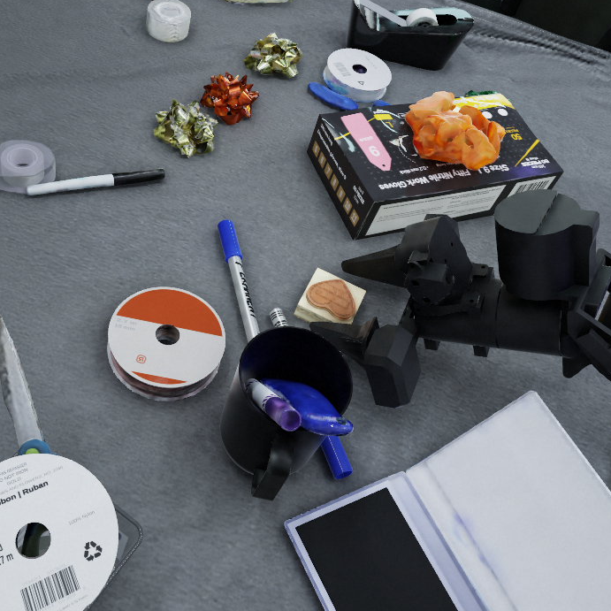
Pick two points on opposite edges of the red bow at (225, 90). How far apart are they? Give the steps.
Actual size: about 6.3 cm
Edge pixels: (210, 79), (251, 111)
Size in pixels = sqrt((251 - 210)^2 + (111 - 79)^2) = 52 px
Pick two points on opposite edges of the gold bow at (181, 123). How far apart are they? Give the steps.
Actual size: about 6.4 cm
Edge pixels: (164, 111), (213, 144)
Size in pixels = sqrt((213 - 164)^2 + (144 - 111)^2) = 59 px
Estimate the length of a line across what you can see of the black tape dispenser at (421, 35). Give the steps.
Actual size: about 14.7 cm
Edge pixels: (348, 23), (462, 42)
Size in pixels = sqrt((462 - 348)^2 + (42 - 23)^2) = 116 px
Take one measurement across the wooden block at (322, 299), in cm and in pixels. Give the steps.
Actual size: about 5.1 cm
Edge pixels: (305, 291), (355, 315)
Size in pixels = sqrt((355 - 305)^2 + (315 - 291)^2) = 55 px
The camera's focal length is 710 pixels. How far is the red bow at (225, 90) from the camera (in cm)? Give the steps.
Distance = focal length * actual size / size in pixels = 710 * 6.3 / 52 = 86.0 cm
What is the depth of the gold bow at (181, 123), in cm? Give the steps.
Distance = focal length * actual size / size in pixels = 710 * 6.4 / 59 = 77.0 cm
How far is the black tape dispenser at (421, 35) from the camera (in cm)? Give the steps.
Distance = focal length * actual size / size in pixels = 710 * 14.7 / 116 = 90.0 cm
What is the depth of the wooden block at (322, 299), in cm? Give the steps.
Distance = focal length * actual size / size in pixels = 710 * 5.1 / 55 = 65.8 cm
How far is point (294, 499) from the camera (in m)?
0.558
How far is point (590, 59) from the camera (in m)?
1.016
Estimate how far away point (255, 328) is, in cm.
63.3
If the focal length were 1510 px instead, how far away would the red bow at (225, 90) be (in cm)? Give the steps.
Distance = focal length * actual size / size in pixels = 1510 * 6.3 / 52 = 182.9 cm
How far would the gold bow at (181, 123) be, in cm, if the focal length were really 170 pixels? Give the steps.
Distance = focal length * actual size / size in pixels = 170 * 6.4 / 59 = 18.4 cm
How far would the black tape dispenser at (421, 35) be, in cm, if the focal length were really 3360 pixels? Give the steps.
Distance = focal length * actual size / size in pixels = 3360 * 14.7 / 116 = 425.8 cm
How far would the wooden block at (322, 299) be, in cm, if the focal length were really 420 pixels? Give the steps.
Distance = focal length * actual size / size in pixels = 420 * 5.1 / 55 = 38.9 cm
